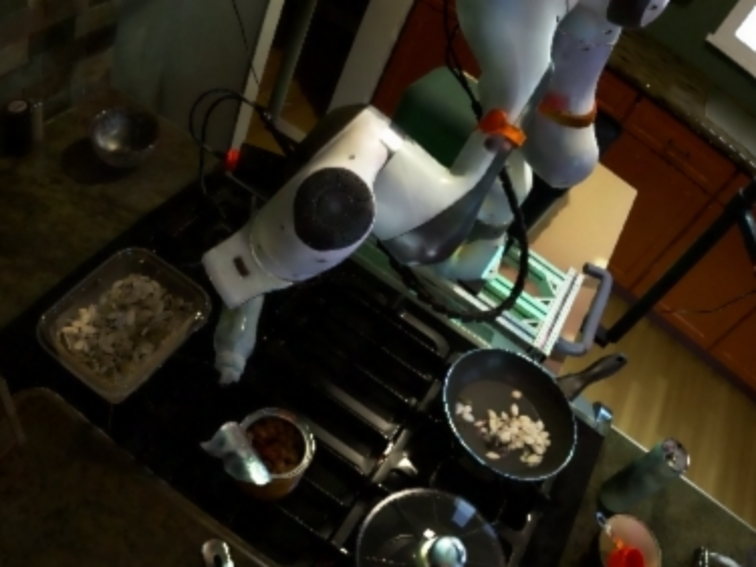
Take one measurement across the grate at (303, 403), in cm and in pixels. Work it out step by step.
Real size ~ 21.2 cm
Opposite edges: (248, 363), (380, 459)
Apparent size = sqrt((380 - 248)**2 + (459 - 363)**2) = 163 px
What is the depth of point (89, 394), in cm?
75.0
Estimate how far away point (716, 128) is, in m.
2.08
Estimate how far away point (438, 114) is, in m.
1.17
